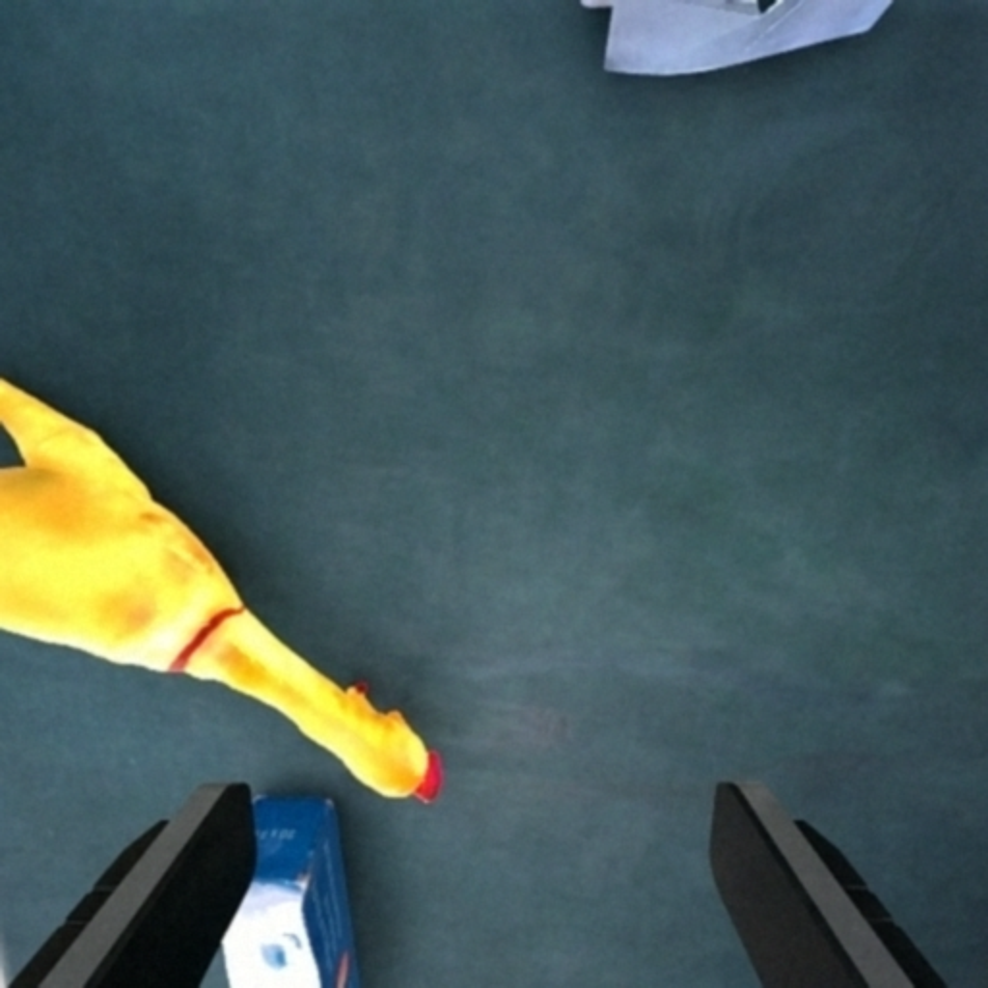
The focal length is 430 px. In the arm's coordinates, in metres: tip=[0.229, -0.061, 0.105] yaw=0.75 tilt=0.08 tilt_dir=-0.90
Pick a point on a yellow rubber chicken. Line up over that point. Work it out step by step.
Yellow rubber chicken: pixel (87, 527)
Going straight down, the gripper lands at: (491, 536)
Error right in the picture ≈ -0.163 m
Error up in the picture ≈ 0.021 m
Picture right, in the arm's axes = (cos(yaw), sin(yaw)) = (cos(0.75), sin(0.75)) = (0.732, 0.682)
Picture up, in the arm's axes = (-sin(yaw), cos(yaw)) = (-0.682, 0.732)
Move = error right × picture right + error up × picture up = -0.163 × (0.732, 0.682) + 0.021 × (-0.682, 0.732) = (-0.134, -0.096) m
Target = tip + move = (0.229, -0.061) + (-0.134, -0.096) = (0.095, -0.157) m
Distance to move = √((-0.134)² + (-0.096)²) = 0.165 m
Lined up before moving (within 0.02 m)? 0.165 ≥ 0.02, so no
